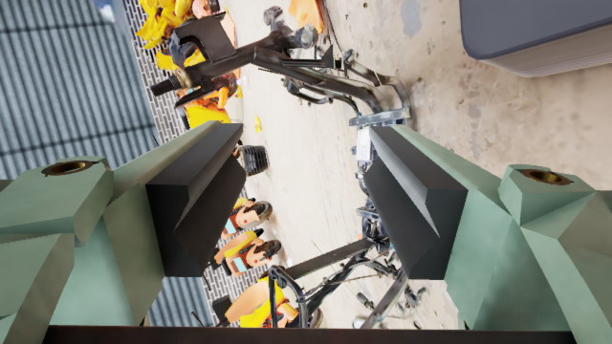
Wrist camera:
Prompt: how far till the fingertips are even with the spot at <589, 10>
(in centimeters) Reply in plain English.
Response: The approach-axis offset between the TCP and the spot at <589, 10> is 17.4 cm.

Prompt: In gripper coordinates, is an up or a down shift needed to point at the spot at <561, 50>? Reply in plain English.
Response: For pointing at the spot at <561, 50>, the required vertical shift in the end effector's frame is up.

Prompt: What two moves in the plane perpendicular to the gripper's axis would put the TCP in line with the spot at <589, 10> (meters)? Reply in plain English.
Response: The in-plane displacement from the gripper axis to the spot at <589, 10> amounts to 0.242 m to the right and 0.068 m up.

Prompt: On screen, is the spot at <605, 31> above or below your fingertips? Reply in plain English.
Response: The spot at <605, 31> appears above the fingertips in the frame.

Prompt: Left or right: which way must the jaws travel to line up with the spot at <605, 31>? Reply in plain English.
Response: For alignment with the spot at <605, 31>, the direction of travel is right.

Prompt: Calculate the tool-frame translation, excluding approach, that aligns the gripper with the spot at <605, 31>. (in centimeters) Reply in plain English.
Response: The sideways and vertical offset from the gripper's axis to the spot at <605, 31> is 26.9 cm to the right and 5.3 cm up.

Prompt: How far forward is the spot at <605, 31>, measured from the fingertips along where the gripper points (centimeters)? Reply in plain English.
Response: The spot at <605, 31> lies ahead of the gripper tips, along the gripper axis, by 18.1 cm.

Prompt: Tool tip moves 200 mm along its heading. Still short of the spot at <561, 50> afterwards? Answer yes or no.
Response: yes

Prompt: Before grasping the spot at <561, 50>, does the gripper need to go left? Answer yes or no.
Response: no

